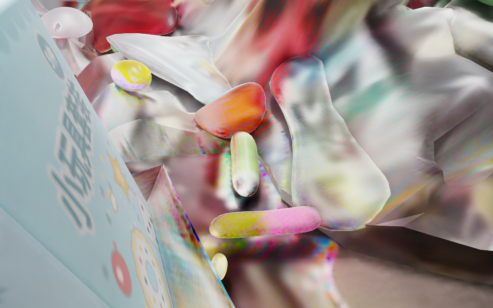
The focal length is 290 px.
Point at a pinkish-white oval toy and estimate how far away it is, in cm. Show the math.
Position in the image: (69, 23)
Edge pixels: (59, 7), (76, 37)
Span in pixels = sqrt((76 - 59)^2 + (37 - 7)^2) = 34 px
Actual span: about 2.3 cm
Distance = focal length * actual span / span in pixels = 290 * 2.3 / 34 = 19.6 cm
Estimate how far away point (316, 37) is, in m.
0.135
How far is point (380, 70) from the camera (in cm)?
10.6
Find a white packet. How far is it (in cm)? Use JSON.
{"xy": [188, 53], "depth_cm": 17.2}
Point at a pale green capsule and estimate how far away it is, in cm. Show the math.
Position in the image: (250, 172)
Edge pixels: (231, 164), (258, 163)
Span in pixels = sqrt((258 - 231)^2 + (164 - 163)^2) = 27 px
Actual span: about 1.1 cm
Distance = focal length * actual span / span in pixels = 290 * 1.1 / 27 = 11.8 cm
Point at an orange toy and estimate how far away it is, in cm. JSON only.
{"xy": [250, 108], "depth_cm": 14.0}
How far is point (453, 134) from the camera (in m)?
0.085
